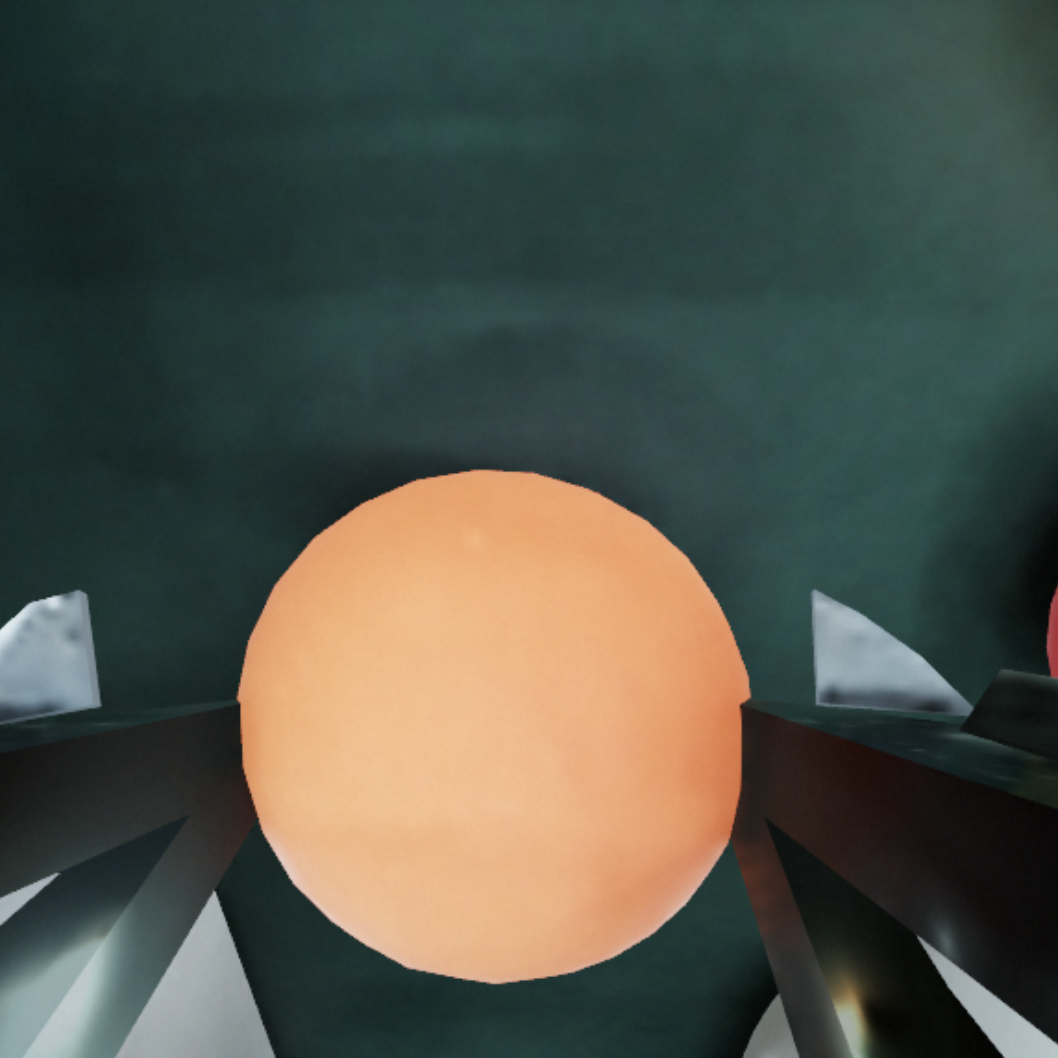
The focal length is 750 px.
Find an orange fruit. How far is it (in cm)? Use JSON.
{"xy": [481, 722], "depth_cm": 6.1}
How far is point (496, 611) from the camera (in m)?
0.064
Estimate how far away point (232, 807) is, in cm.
7.5
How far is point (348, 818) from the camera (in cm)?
6.4
